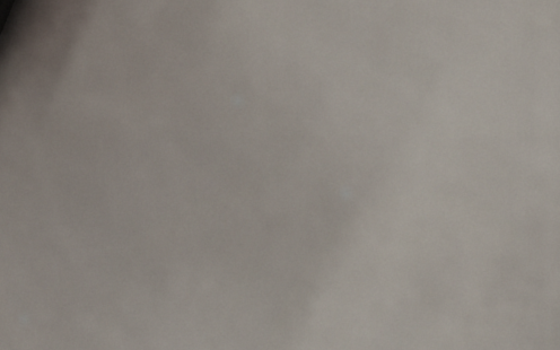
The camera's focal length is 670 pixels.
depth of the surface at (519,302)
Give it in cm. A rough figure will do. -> approximately 31 centimetres
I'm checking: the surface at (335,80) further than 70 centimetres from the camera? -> no
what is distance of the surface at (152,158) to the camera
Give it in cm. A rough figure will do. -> approximately 33 centimetres
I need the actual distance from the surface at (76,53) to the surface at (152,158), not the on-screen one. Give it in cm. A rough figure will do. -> approximately 6 centimetres
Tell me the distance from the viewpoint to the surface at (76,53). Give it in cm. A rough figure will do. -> approximately 33 centimetres
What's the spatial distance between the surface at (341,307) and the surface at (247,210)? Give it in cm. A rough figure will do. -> approximately 7 centimetres
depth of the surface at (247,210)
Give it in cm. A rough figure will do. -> approximately 33 centimetres
